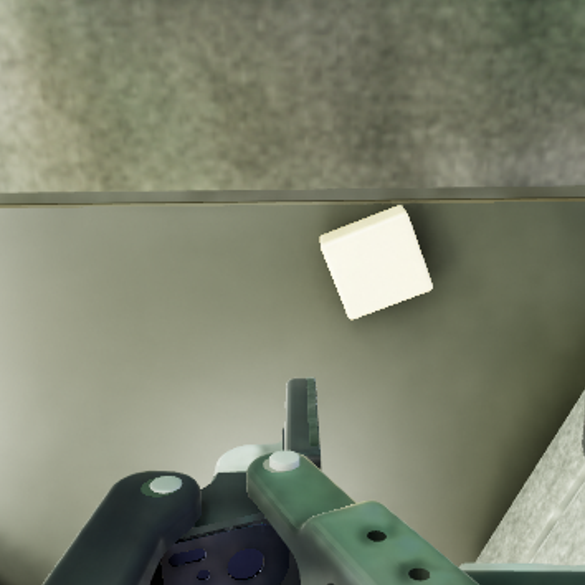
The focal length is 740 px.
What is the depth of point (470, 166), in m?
0.981
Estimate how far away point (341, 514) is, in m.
0.098
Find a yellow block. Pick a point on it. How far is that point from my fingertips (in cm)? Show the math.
Where the fingertips would meet: at (447, 409), depth: about 17.1 cm
Yellow block: at (380, 265), depth: about 25.8 cm
Forward = object depth - fingertip depth = 25.8 - 17.1 = 8.7 cm
Right of the fingertips: about -0.9 cm
Down from the fingertips: about -4.2 cm
Total distance = sqrt(forward^2 + right^2 + down^2) = sqrt(8.7^2 + (-0.9)^2 + (-4.2)^2) = 9.7 cm
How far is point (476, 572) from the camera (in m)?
0.095
